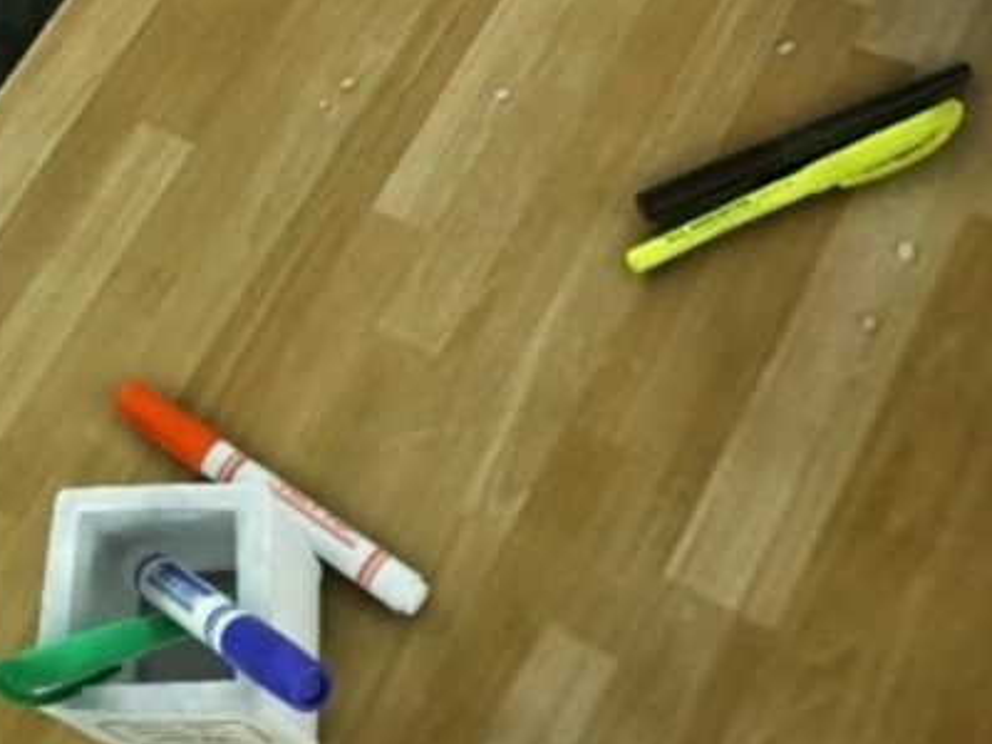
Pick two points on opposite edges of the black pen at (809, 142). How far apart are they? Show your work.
Physical span ~ 13.8 cm
Endpoints: (642, 217), (971, 70)
Span in the image = sqrt((971 - 642)**2 + (217 - 70)**2) = 360 px
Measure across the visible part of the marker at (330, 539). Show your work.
Physical span ~ 9.5 cm
Endpoints: (206, 454), (421, 602)
Span in the image = sqrt((421 - 206)**2 + (602 - 454)**2) = 261 px
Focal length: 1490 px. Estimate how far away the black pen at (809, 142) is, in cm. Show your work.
Distance from the camera = focal length * physical span / span in the image = 1490 * 13.8 / 360 = 57.1 cm
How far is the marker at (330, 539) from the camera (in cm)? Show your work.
Distance from the camera = focal length * physical span / span in the image = 1490 * 9.5 / 261 = 54.2 cm
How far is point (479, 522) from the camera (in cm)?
52.9
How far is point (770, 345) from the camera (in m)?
0.539
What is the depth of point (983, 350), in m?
0.526
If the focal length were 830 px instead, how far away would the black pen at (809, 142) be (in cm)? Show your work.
Distance from the camera = focal length * physical span / span in the image = 830 * 13.8 / 360 = 31.8 cm
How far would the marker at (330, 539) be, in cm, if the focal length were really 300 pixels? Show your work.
Distance from the camera = focal length * physical span / span in the image = 300 * 9.5 / 261 = 10.9 cm
